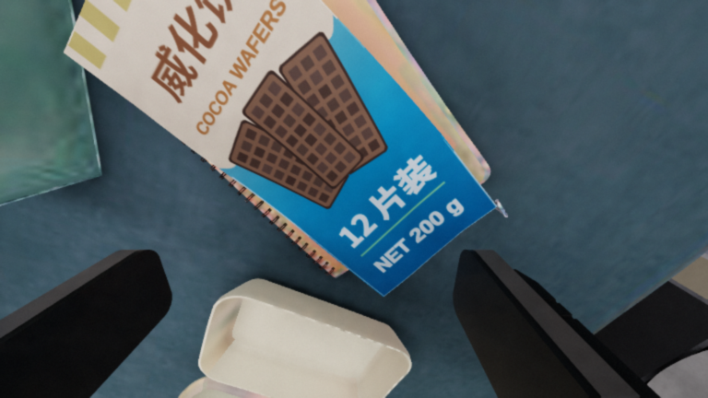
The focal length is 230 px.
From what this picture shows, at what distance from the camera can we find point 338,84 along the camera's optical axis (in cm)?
11.0

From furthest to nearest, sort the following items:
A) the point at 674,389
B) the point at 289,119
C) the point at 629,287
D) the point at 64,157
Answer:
the point at 674,389 → the point at 629,287 → the point at 64,157 → the point at 289,119

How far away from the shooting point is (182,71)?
110 millimetres

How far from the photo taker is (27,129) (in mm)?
140

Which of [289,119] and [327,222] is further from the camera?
[327,222]

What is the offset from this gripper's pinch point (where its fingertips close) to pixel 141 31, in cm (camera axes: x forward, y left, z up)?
(3.0, 8.2, 9.5)

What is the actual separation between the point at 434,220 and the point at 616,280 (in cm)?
21.2

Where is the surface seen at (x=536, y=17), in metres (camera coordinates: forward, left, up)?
(0.139, -0.108, 0.107)

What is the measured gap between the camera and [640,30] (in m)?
0.139

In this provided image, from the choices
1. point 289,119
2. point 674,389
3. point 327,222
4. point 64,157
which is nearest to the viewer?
point 289,119

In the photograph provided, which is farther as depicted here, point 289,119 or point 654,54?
point 654,54

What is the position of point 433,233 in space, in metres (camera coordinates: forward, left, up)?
(0.139, -0.047, -0.020)

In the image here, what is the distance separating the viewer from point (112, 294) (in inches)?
2.11

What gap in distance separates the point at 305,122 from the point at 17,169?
0.180m

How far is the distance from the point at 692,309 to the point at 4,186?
1.951ft

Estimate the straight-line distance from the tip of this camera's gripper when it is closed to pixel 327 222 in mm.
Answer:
65

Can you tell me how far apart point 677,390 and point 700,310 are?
0.086 meters

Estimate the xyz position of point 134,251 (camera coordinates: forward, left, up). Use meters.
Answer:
(0.061, 0.057, -0.014)

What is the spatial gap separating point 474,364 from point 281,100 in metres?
0.326

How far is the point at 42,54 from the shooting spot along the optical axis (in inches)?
5.46

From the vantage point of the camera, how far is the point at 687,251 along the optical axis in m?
0.196

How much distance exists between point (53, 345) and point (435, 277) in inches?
8.79

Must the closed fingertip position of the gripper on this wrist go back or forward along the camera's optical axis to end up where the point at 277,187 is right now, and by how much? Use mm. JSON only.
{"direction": "forward", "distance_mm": 57}

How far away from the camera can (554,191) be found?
0.180 metres

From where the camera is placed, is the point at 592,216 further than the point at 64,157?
Yes

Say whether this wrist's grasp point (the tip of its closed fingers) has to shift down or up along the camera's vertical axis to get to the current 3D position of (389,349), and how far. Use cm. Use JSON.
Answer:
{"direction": "down", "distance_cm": 13.5}

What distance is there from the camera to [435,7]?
139 mm
